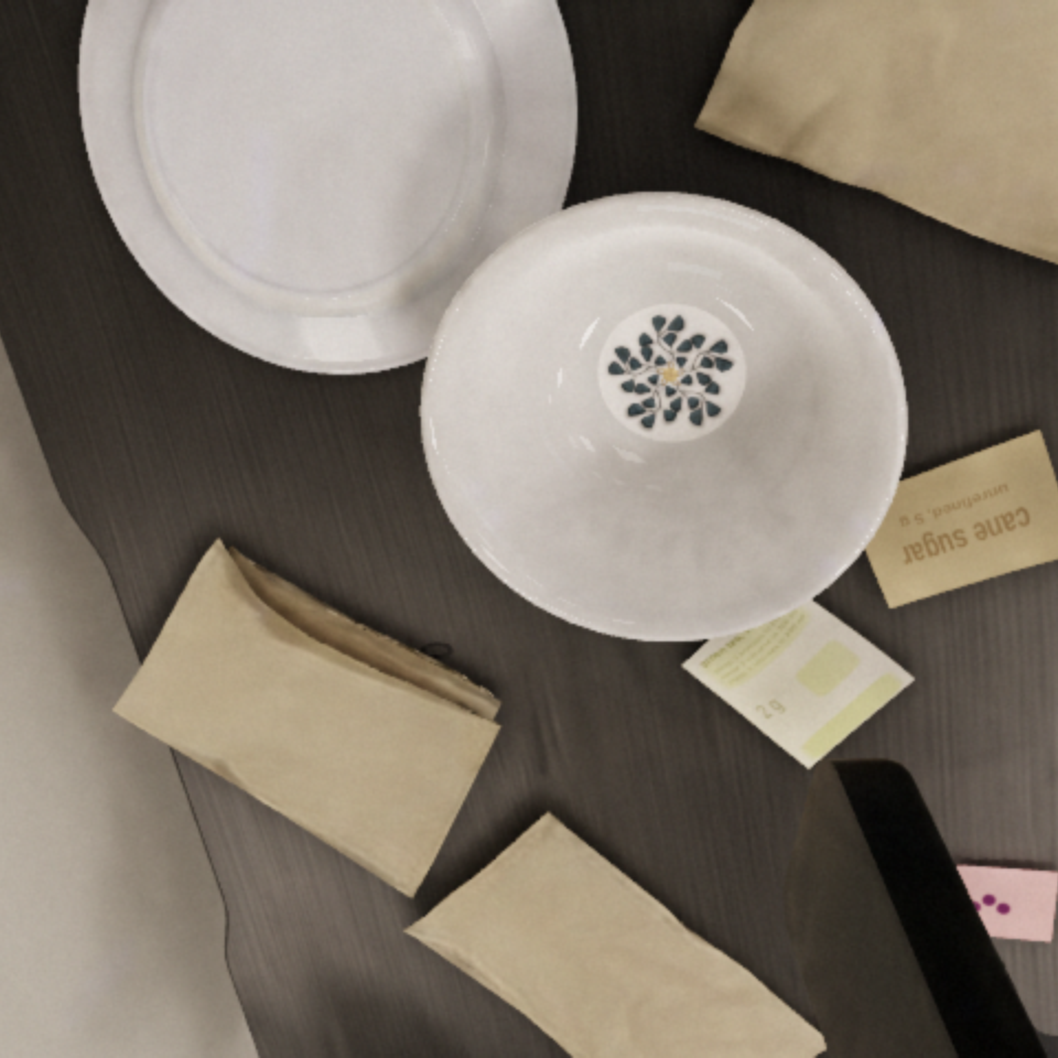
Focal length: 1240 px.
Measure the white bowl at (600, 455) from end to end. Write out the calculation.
True size ≈ 14.5 cm
Edges: (421, 416), (907, 416)
Size in pixels = 907 - 421 = 486 px
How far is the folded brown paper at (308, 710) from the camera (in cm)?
53.9
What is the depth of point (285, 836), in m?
0.598
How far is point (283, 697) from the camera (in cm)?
53.5
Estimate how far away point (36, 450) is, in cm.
71.0
